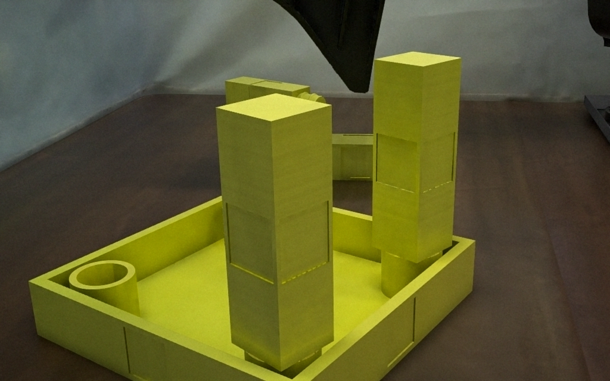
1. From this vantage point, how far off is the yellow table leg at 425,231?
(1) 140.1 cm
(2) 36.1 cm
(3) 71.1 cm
(2) 36.1 cm
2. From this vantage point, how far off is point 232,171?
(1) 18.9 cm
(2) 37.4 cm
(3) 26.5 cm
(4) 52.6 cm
(3) 26.5 cm
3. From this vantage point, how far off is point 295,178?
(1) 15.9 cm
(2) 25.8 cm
(2) 25.8 cm
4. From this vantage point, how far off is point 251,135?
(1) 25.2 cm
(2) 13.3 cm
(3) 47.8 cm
(1) 25.2 cm
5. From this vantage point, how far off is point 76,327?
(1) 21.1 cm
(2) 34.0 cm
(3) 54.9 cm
(2) 34.0 cm
